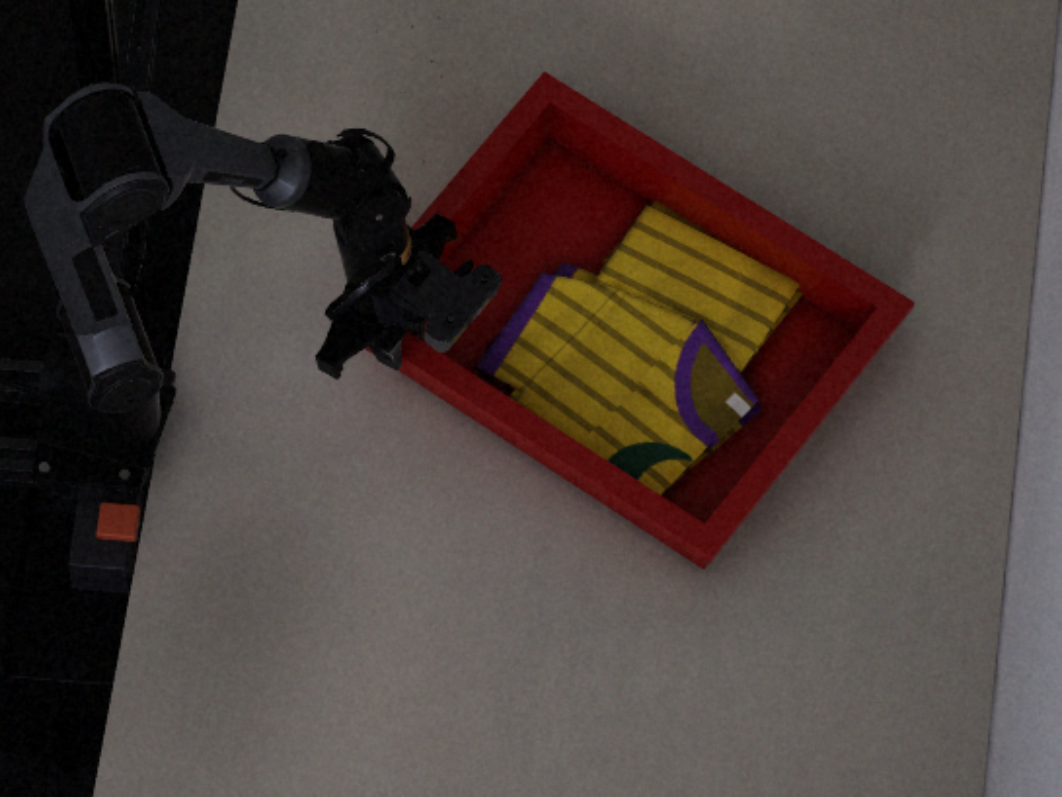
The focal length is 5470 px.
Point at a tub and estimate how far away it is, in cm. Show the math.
Location: (538, 199)
Edges: (439, 195), (810, 436)
Size in the image = √((810 − 439)² + (436 − 195)²) = 442 px
Real size ≈ 37.2 cm
Distance = focal length × real size / size in the image = 5470 × 37.2 / 442 = 460.4 cm
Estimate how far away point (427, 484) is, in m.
4.460
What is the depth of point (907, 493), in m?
4.444
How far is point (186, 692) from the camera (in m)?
4.373
